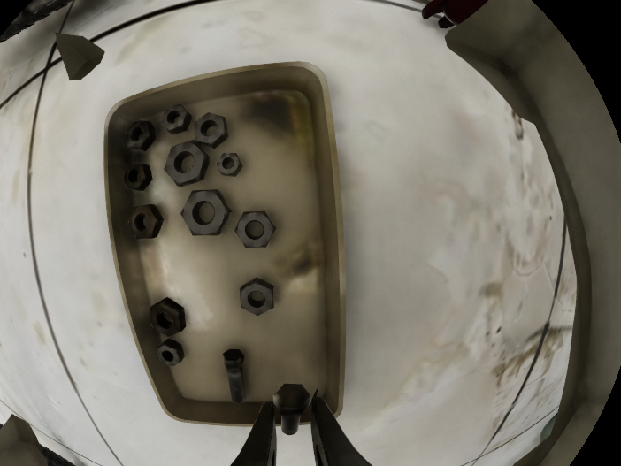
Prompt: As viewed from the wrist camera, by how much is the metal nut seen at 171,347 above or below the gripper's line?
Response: The metal nut seen at 171,347 is 9 millimeters up.

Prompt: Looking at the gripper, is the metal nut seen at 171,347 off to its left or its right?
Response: The metal nut seen at 171,347? left.

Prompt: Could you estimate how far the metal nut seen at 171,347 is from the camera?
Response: I'd estimate 108 millimeters.

